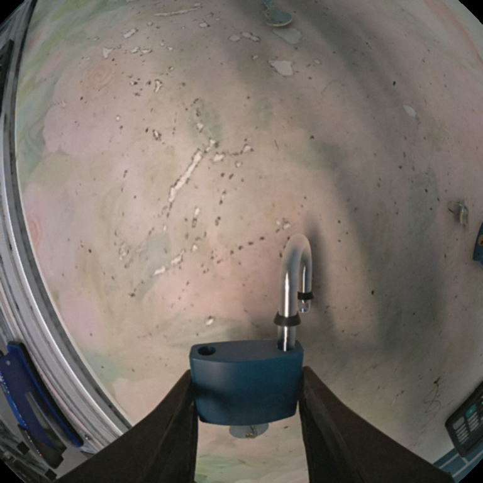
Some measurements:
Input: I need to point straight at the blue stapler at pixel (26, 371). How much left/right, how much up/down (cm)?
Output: 22.7 to the left / 8.1 down
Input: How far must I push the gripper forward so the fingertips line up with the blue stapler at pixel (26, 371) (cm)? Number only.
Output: 1.4
